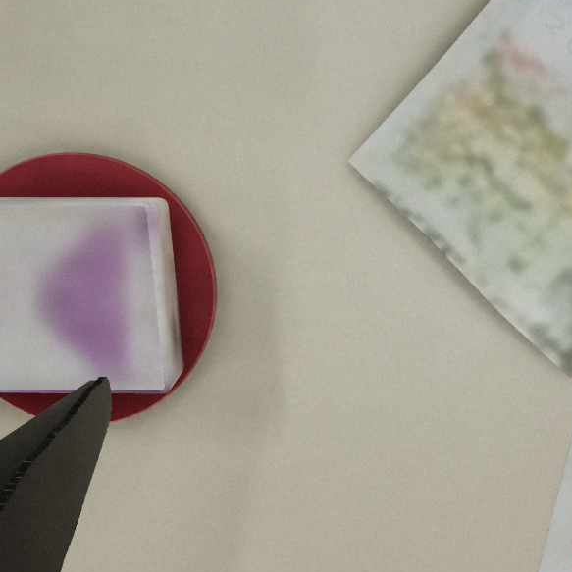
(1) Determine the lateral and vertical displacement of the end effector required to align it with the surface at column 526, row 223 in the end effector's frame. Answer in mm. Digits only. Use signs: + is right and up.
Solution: [60, -10]
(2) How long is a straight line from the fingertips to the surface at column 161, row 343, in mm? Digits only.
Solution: 104
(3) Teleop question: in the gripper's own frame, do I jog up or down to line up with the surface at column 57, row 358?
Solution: down
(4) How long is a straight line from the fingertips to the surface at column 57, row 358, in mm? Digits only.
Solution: 122
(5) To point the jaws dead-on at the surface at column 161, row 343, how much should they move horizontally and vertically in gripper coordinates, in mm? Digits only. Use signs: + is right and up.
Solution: [-51, -37]
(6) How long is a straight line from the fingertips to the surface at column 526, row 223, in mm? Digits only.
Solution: 127
